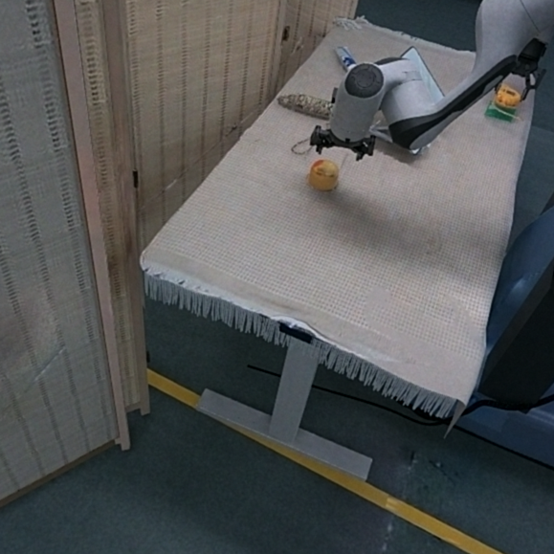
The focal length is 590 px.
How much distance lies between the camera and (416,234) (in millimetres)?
1403

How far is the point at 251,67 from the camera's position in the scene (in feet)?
5.621

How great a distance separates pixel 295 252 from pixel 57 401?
2.167ft

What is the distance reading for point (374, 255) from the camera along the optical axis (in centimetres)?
133.9

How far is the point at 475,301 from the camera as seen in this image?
1.283 metres

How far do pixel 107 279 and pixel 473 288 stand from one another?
77.9 centimetres

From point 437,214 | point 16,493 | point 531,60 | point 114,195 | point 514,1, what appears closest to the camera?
point 514,1

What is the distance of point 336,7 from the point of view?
2.273 m

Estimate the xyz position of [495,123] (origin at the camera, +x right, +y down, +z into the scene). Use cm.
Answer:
(65.3, -45.9, 177.6)

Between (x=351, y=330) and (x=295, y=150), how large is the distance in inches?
23.18

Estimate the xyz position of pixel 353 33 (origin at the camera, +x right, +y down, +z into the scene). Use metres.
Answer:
(0.267, -0.848, 2.060)

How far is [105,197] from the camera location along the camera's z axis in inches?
46.26

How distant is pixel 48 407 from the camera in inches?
54.74

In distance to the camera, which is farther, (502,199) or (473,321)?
(502,199)

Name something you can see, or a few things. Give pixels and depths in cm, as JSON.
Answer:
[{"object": "orange jelly cup", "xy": [315, 178], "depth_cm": 145.3}]

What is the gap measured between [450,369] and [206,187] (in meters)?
0.697

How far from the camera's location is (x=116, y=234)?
1.259 m

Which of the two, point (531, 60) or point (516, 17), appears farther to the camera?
point (531, 60)
